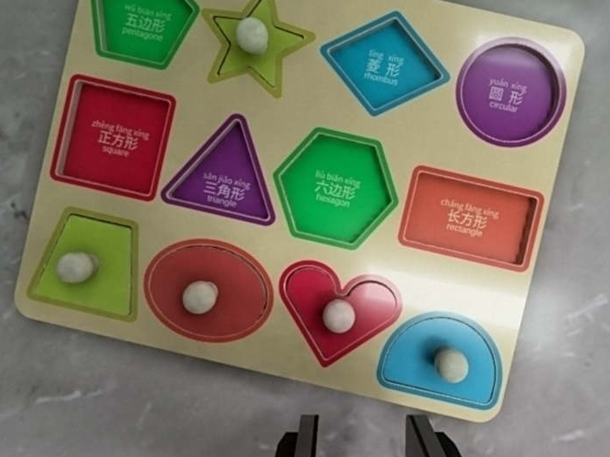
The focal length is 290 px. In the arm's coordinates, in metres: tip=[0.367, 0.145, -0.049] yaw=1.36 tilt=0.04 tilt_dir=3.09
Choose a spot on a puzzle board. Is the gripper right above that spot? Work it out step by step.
Puzzle board: at (161, 148)
Going straight down, the gripper lands at: (356, 392)
Gap right in the image ≈ -0.089 m
Gap up in the image ≈ 0.113 m
Image right, in the arm's axes = (cos(yaw), sin(yaw)) = (cos(1.36), sin(1.36)) = (0.209, 0.978)
Image up, in the arm's axes = (-sin(yaw), cos(yaw)) = (-0.978, 0.209)
Move = gap right × image right + gap up × image up = -0.089 × (0.209, 0.978) + 0.113 × (-0.978, 0.209) = (-0.129, -0.063) m
Goal = tip + move = (0.367, 0.145) + (-0.129, -0.063) = (0.238, 0.082) m
Length of the move = √((-0.129)² + (-0.063)²) = 0.144 m
Lined up (within 0.02 m)? 0.144 ≥ 0.02, so no
